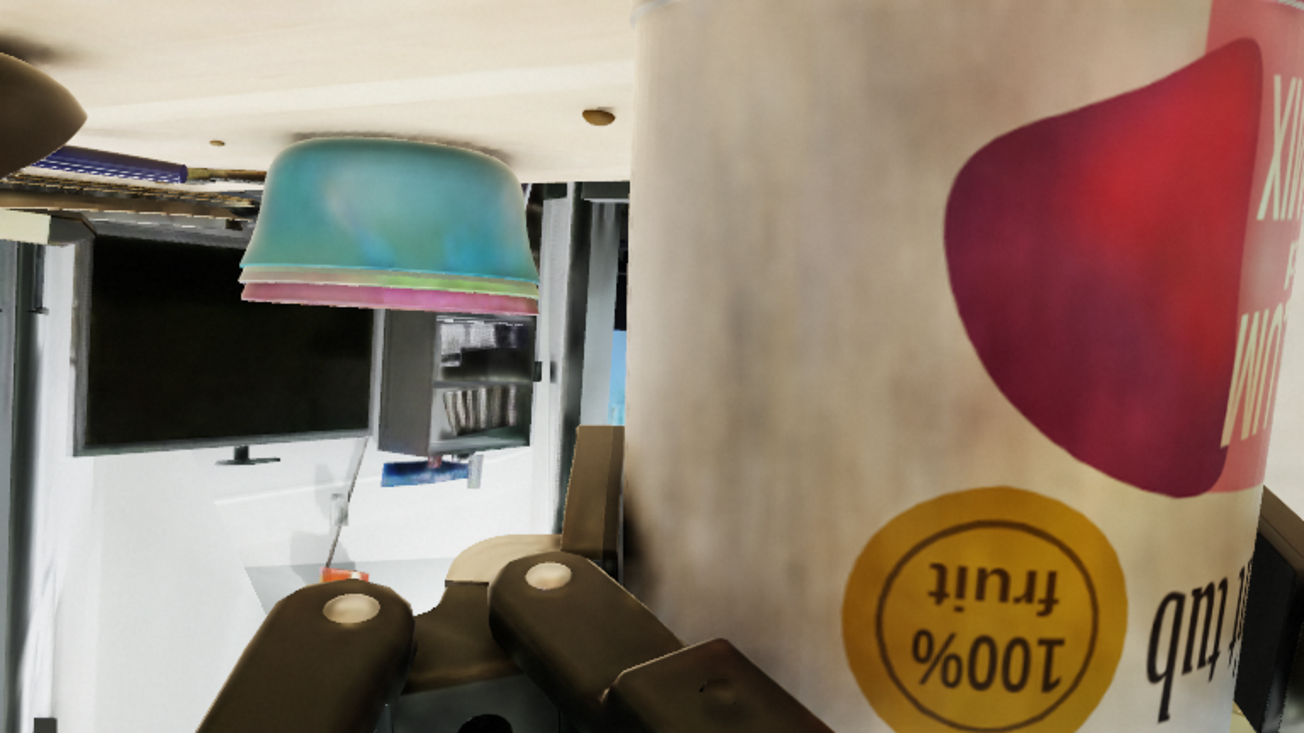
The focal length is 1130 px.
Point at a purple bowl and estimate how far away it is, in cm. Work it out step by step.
Pixel: (274, 294)
Edges: (243, 290), (536, 305)
Apparent size = √((536 - 243)² + (305 - 290)²) = 293 px
Physical size ≈ 11.2 cm
Distance = focal length × physical size / apparent size = 1130 × 11.2 / 293 = 43.2 cm
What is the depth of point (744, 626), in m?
0.114
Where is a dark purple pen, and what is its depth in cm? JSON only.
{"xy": [107, 158], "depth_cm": 44.7}
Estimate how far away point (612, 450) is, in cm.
14.4
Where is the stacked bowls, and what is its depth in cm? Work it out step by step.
Pixel: (389, 277)
Edges: (243, 272), (538, 289)
Apparent size = √((538 - 243)² + (289 - 272)²) = 295 px
Physical size ≈ 11.3 cm
Distance = focal length × physical size / apparent size = 1130 × 11.3 / 295 = 43.3 cm
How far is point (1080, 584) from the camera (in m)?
0.105
